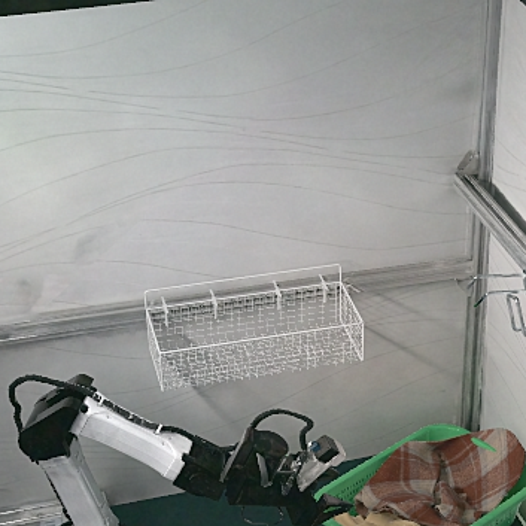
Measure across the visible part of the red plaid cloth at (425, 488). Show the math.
Real span: about 30.4 cm
Edges: (354, 499), (521, 474)
Span in pixels = sqrt((521 - 354)^2 + (499 - 474)^2) = 169 px
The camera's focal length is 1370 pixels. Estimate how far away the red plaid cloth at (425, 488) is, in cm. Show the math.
Distance = focal length * real span / span in pixels = 1370 * 30.4 / 169 = 246.4 cm
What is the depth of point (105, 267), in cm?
234.3
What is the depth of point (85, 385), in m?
2.100
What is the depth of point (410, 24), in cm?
227.3
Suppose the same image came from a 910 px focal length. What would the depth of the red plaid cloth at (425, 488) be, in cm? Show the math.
Distance = focal length * real span / span in pixels = 910 * 30.4 / 169 = 163.7 cm
